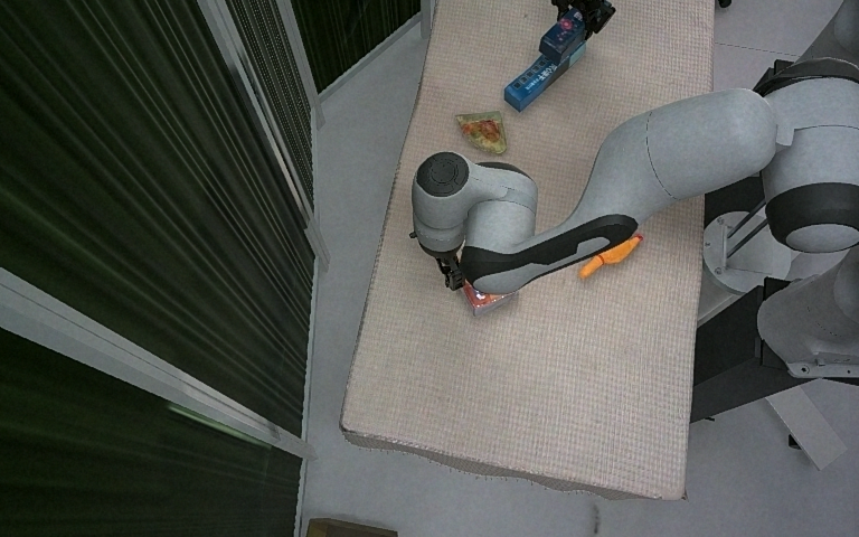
Before the grasp: does the green snack bag fit within a 0.04 metres grip aperture?
A) No
B) Yes
Answer:
A) No
If you stretched a string from the dark blue box seen at (560, 48) straight to the green snack bag seen at (475, 126), how long would it be?
A) 0.51 metres
B) 0.22 metres
C) 0.14 metres
D) 0.33 metres
Answer:
B) 0.22 metres
